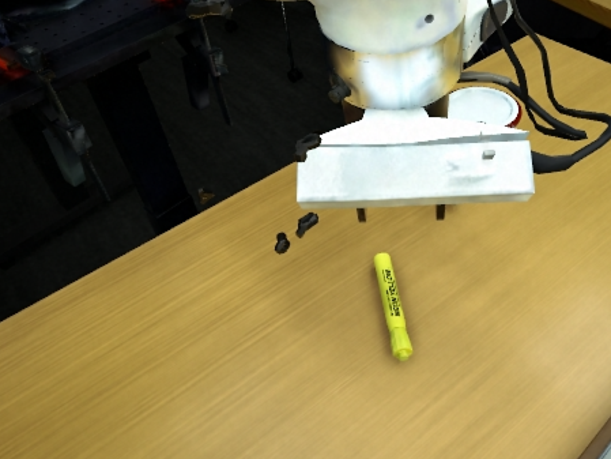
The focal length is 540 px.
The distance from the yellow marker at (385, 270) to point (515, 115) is 224 mm.
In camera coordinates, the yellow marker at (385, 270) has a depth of 548 mm.
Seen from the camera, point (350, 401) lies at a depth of 478 mm.
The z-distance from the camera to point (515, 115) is 573 mm.
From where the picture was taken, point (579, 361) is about 471 mm away.
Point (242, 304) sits 565 mm from the camera.
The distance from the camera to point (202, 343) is 539 mm.
